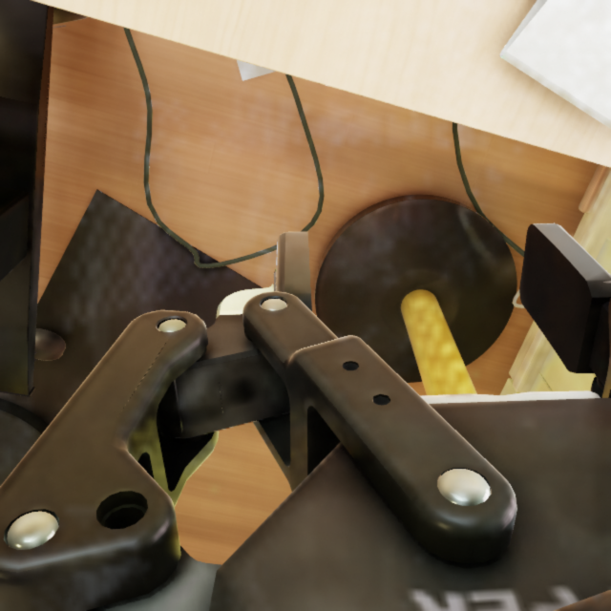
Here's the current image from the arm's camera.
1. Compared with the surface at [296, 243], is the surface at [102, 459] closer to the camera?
yes
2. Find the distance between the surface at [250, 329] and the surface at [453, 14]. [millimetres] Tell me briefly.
Approximately 230 millimeters.
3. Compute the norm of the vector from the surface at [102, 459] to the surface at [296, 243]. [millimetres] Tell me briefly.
Around 79 millimeters, point to point.
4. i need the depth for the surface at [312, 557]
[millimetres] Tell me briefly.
Depth: 73 millimeters.
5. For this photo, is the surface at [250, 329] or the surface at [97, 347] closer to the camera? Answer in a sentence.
The surface at [250, 329] is closer to the camera.
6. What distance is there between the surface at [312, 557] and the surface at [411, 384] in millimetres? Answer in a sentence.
It comes to 1201 millimeters.
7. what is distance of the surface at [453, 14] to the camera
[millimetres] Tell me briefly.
Roughly 290 millimeters.
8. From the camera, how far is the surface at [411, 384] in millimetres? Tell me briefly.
Roughly 1250 millimeters.
